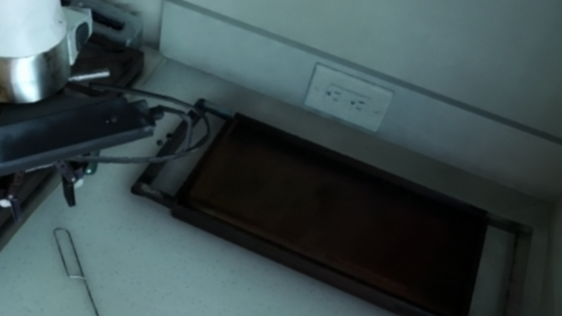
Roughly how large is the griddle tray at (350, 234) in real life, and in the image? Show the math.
Physical size ≈ 46.4 cm
Edges: (194, 166), (523, 295)
Size in the image = sqrt((523 - 194)^2 + (295 - 166)^2) = 353 px
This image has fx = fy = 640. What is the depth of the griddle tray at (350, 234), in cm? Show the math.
Depth = focal length * physical size / size in the image = 640 * 46.4 / 353 = 84.1 cm
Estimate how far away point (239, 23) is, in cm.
100.1
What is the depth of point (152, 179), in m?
0.88
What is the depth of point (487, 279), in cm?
86.8
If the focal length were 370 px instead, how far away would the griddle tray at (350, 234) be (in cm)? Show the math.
Depth = focal length * physical size / size in the image = 370 * 46.4 / 353 = 48.6 cm
